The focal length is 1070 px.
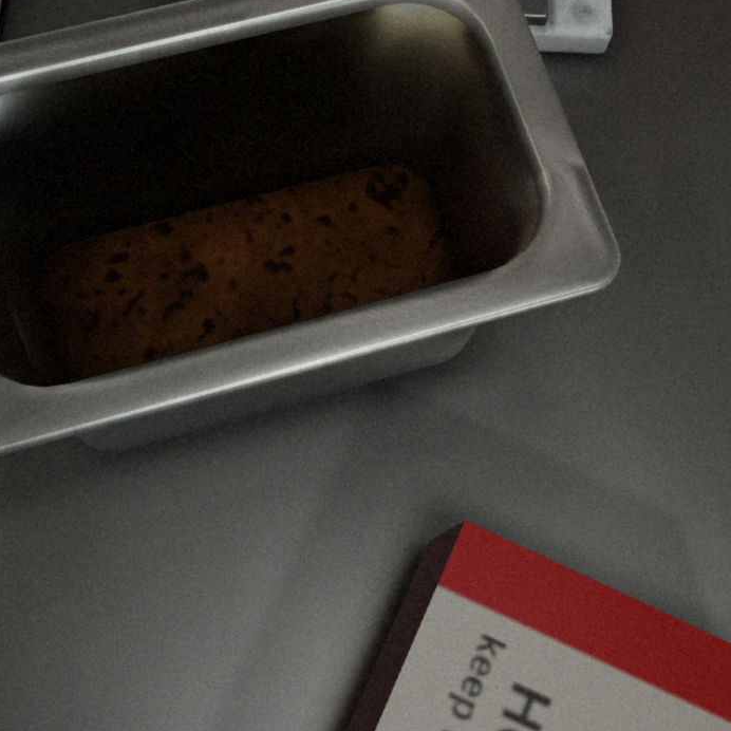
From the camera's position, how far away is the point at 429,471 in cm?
35.8

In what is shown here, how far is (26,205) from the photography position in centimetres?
33.0

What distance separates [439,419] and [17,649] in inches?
6.11

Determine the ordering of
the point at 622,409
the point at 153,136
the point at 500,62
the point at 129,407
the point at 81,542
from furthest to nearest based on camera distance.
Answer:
the point at 622,409
the point at 81,542
the point at 153,136
the point at 500,62
the point at 129,407

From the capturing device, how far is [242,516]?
13.80 inches

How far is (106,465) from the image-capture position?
0.35 metres

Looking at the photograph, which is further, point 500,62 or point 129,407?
point 500,62

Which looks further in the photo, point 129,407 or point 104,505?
point 104,505

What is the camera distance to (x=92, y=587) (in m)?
0.34

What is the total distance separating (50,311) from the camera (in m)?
0.35

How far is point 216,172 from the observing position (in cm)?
34.9

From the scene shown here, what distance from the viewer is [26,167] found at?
316 mm

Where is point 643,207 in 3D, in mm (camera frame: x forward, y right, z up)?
(393, 102, 58)

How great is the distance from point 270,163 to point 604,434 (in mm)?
145

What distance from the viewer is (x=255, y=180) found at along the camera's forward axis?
35.9 cm

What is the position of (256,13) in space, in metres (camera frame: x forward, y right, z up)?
(0.292, -0.030, 0.096)

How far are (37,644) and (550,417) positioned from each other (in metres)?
0.18

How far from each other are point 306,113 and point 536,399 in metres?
0.12

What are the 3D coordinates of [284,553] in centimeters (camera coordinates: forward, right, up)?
(34.7, -2.6, -6.1)

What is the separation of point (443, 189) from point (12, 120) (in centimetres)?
13.9

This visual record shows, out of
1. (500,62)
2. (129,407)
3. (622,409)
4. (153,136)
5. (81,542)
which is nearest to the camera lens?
(129,407)

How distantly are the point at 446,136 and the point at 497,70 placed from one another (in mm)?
52

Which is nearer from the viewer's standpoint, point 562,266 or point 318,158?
point 562,266
